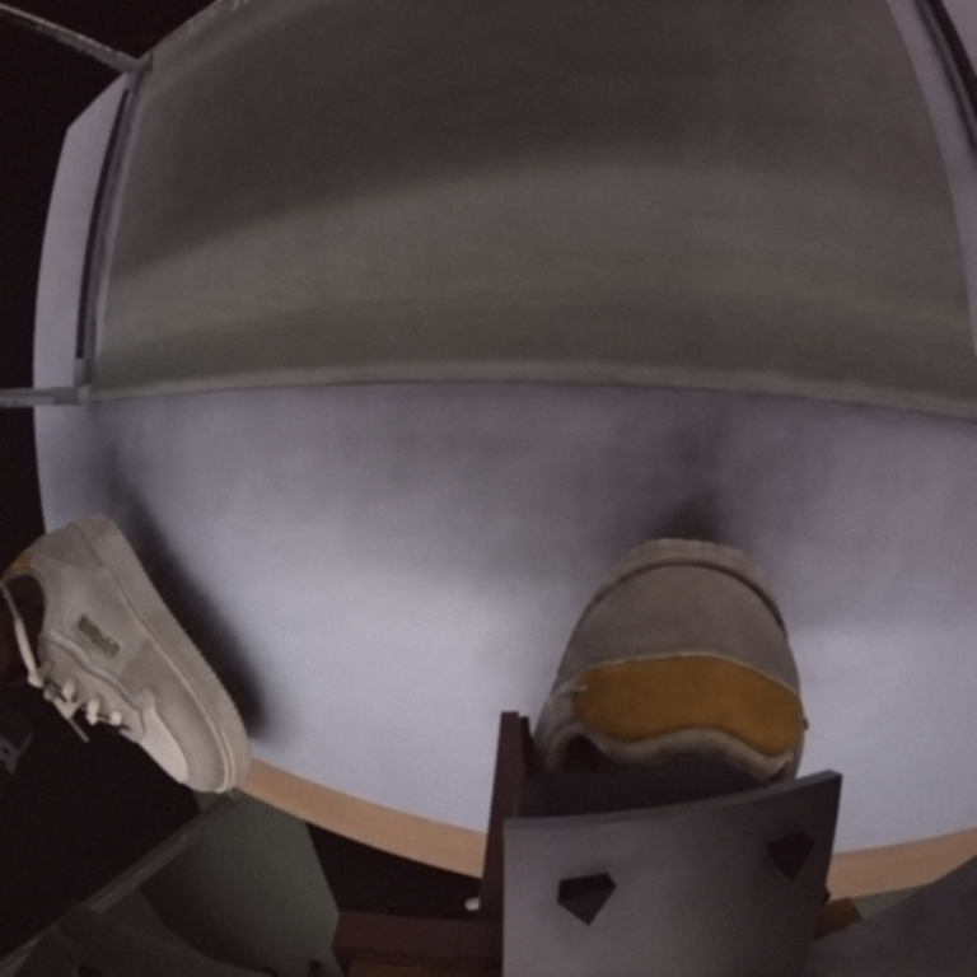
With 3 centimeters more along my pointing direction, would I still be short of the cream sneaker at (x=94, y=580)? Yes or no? yes
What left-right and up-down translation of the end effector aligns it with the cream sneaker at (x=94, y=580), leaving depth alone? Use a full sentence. The planar move that aligns the end effector with the cream sneaker at (x=94, y=580) is 19.9 centimeters to the left and 1.1 centimeters up.
